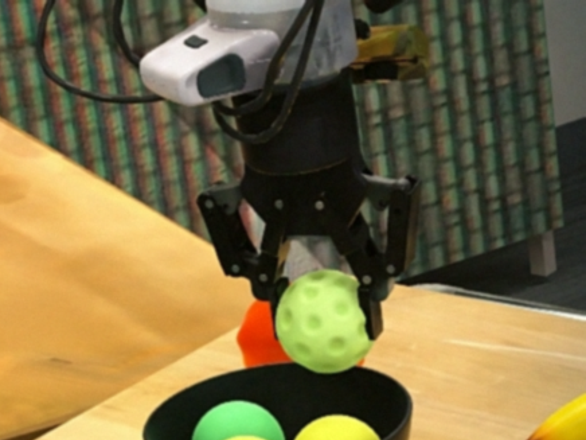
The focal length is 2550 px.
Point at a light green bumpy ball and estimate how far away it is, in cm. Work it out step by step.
Location: (331, 337)
Endpoints: (308, 273), (334, 372)
Apparent size = sqrt((334 - 308)^2 + (372 - 273)^2) = 102 px
Actual size ≈ 6.5 cm
Depth = focal length * actual size / apparent size = 2550 * 6.5 / 102 = 162.5 cm
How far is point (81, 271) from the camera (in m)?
2.47
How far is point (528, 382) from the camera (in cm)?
174.4
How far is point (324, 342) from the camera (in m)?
1.59
